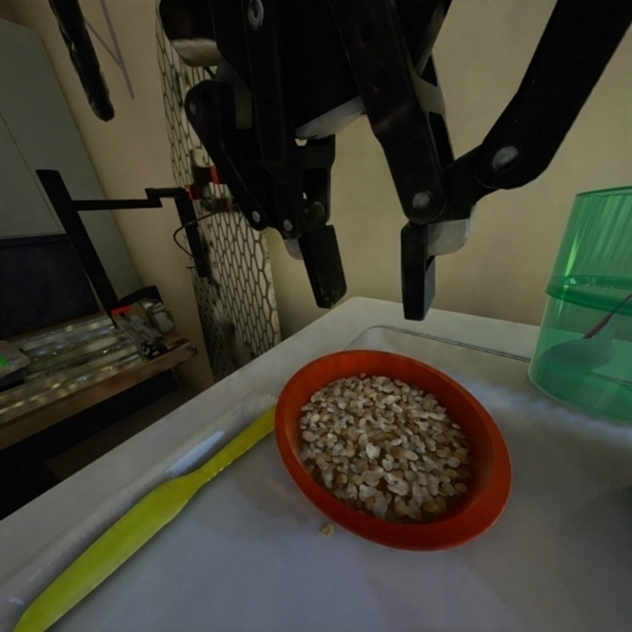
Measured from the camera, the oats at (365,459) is 115 mm away.
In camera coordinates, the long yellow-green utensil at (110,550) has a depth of 111 mm.
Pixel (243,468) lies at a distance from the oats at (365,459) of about 81 mm.
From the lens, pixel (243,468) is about 145 mm away.
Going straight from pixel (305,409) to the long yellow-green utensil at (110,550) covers 113 mm.
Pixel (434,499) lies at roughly 95 mm from the camera.
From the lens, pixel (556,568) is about 91 mm away.
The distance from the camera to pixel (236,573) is 100 mm.
